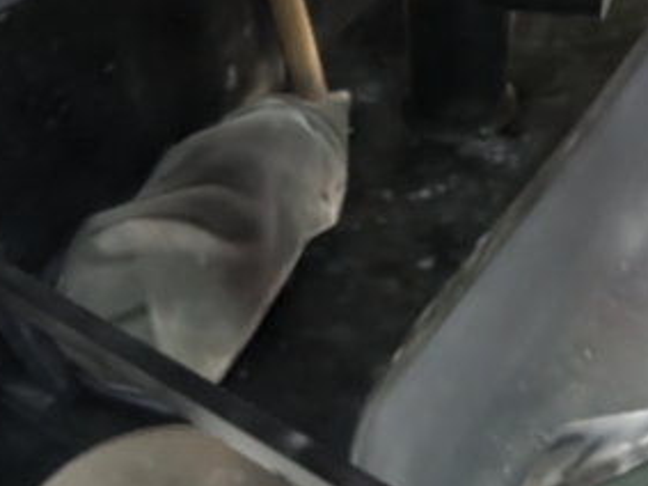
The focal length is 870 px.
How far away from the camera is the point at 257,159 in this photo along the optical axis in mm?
313

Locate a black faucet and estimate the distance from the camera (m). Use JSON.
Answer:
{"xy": [459, 8], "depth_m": 0.335}

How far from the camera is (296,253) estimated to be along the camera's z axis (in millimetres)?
323

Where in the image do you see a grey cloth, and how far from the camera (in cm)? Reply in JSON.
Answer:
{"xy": [218, 184], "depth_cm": 30.3}

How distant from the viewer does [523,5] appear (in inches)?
12.95

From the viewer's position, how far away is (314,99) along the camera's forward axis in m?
0.380

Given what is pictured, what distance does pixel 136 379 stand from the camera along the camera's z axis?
8.69 inches

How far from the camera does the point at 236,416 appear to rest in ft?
0.658

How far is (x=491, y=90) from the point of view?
0.366 m

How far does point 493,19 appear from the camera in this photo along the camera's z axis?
34.2 centimetres

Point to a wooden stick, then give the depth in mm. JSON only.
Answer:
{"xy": [310, 69], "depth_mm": 371}
